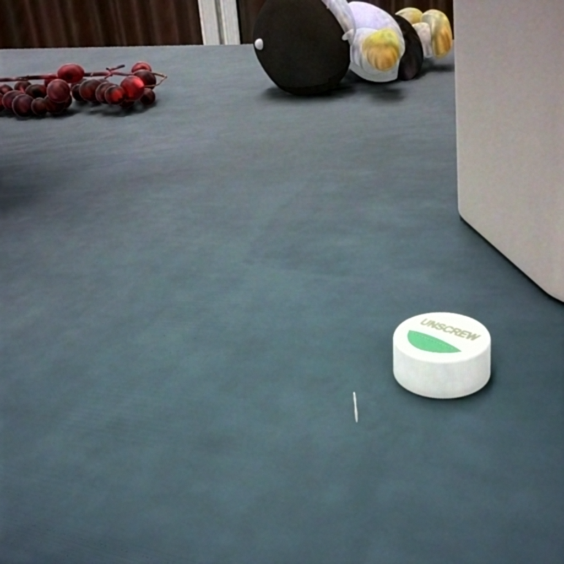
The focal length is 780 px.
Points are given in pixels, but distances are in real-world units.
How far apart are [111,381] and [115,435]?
0.103 ft

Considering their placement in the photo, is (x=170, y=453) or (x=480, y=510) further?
(x=170, y=453)

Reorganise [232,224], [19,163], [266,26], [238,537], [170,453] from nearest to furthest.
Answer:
[238,537]
[170,453]
[232,224]
[19,163]
[266,26]

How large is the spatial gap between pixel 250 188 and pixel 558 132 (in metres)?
0.203

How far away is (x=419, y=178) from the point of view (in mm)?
420

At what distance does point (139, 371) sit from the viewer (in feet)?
0.887

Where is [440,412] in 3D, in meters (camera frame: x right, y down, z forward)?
(0.048, 0.039, 0.235)

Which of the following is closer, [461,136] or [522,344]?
[522,344]

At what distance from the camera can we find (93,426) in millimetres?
244

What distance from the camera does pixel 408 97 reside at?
0.578 meters

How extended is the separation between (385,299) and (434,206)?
0.098 metres

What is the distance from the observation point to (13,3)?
1054 mm

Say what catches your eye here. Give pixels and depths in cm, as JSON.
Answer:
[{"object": "small white cylinder", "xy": [418, 347], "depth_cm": 24.1}]

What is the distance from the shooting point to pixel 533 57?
26.5 cm

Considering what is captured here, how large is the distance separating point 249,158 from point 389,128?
99 mm

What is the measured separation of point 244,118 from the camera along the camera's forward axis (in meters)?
0.566

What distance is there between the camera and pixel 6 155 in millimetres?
534

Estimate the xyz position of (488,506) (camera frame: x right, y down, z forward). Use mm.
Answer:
(53, 57, 198)
